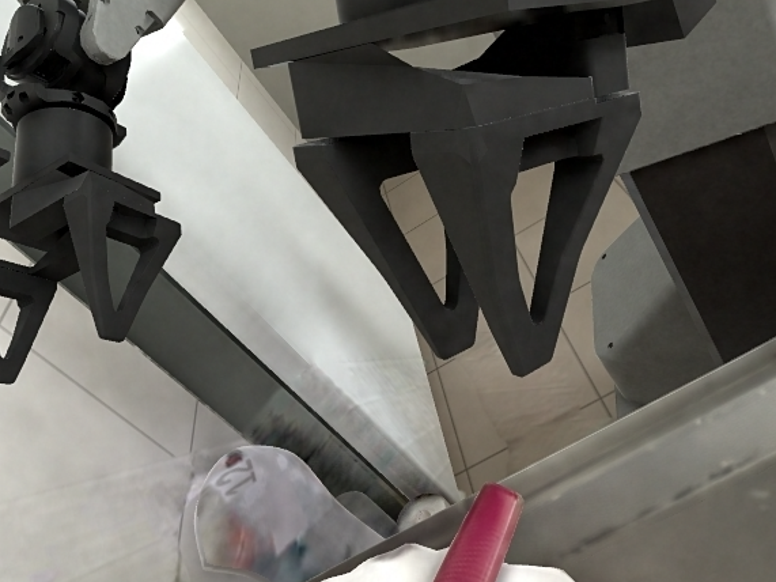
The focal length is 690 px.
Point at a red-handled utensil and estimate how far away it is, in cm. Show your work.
Position in the image: (473, 541)
Opposite edges: (448, 550), (498, 573)
Apparent size = √((498 − 448)² + (573 − 550)²) = 55 px
Real size ≈ 1.8 cm
Distance = focal length × real size ÷ apparent size = 690 × 1.8 ÷ 55 = 22.6 cm
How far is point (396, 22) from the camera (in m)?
0.154
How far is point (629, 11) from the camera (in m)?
0.228
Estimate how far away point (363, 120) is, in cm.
17.5
